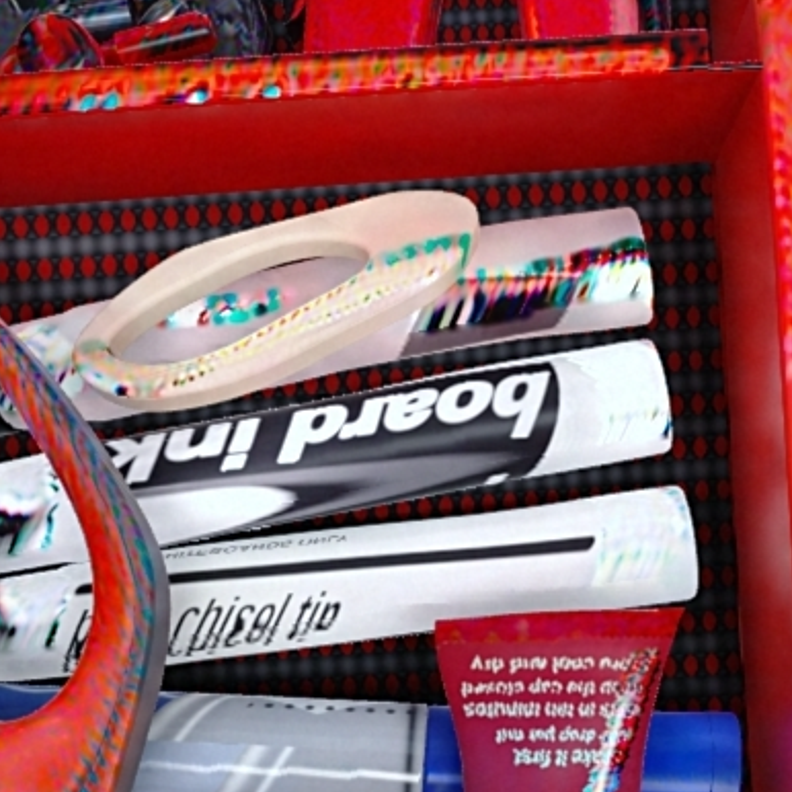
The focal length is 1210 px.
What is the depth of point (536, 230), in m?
0.149
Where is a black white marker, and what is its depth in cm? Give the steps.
Location: (263, 456)
Edges: (378, 388), (400, 501)
Span in pixels = √((400 − 378)² + (501 − 388)²) = 115 px
Actual span ≈ 1.4 cm
Distance = focal length × actual span / span in pixels = 1210 × 1.4 / 115 = 14.7 cm
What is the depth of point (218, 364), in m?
0.139
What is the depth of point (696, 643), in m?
0.165
